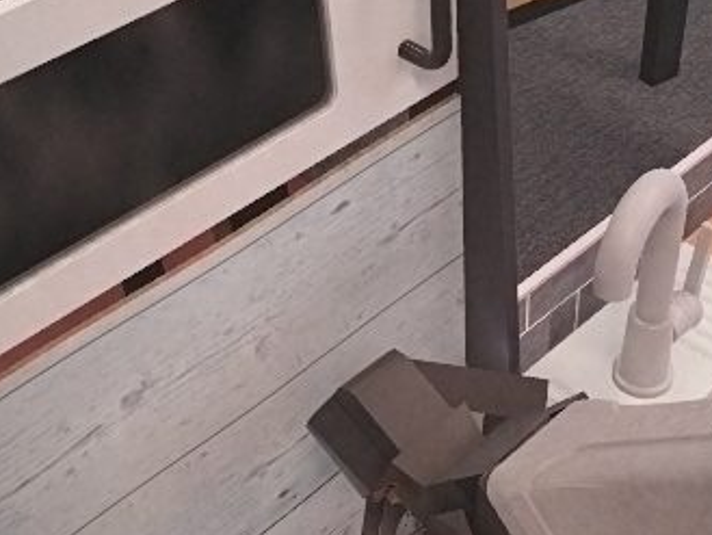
measured distance the point at (x=301, y=414) to the microwave door at (x=122, y=61)	26 cm
d(the tap lever at (x=693, y=302), the tap spout at (x=626, y=235))	19 cm
the tap spout at (x=626, y=235) depth from viewpoint	69 cm
the point at (x=392, y=16) camera range	53 cm
the point at (x=449, y=154) depth value	61 cm
farther of the point at (x=702, y=105) and the tap lever at (x=693, y=302)	the point at (x=702, y=105)
the point at (x=269, y=178) camera depth	52 cm
measured depth of the microwave door at (x=122, y=61)	44 cm
